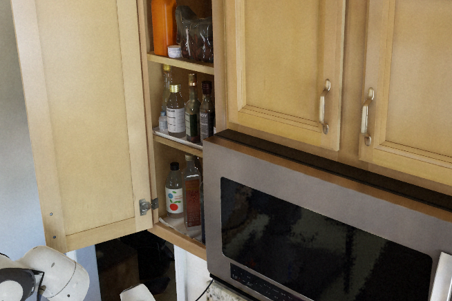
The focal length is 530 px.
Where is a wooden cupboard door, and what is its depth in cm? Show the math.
Pixel: (106, 110)
Endpoints: (25, 106), (142, 89)
Size in pixels = sqrt((142 - 25)^2 + (106 - 89)^2) = 118 px
Physical size ≈ 32.3 cm
Distance = focal length * physical size / size in pixels = 530 * 32.3 / 118 = 145.1 cm
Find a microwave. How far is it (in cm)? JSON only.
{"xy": [267, 210], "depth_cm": 124.8}
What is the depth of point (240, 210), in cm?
131.0
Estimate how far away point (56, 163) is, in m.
1.524
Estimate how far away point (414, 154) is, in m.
1.058
